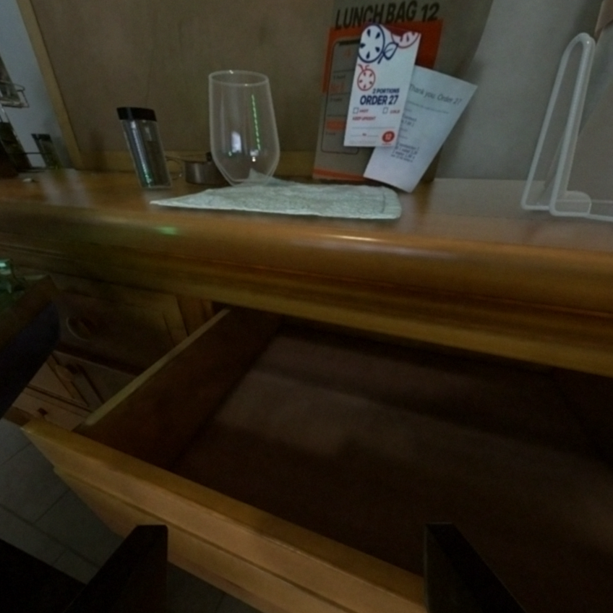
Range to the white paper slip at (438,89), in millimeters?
~340 millimeters.
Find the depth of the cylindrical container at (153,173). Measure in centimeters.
~36.4 centimeters.
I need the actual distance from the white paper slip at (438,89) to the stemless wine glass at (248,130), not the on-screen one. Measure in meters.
~0.232 meters.
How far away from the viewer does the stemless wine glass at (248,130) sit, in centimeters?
~31.7 centimeters.
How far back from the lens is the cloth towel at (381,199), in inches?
~11.0 inches.
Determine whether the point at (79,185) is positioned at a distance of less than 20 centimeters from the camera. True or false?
False.
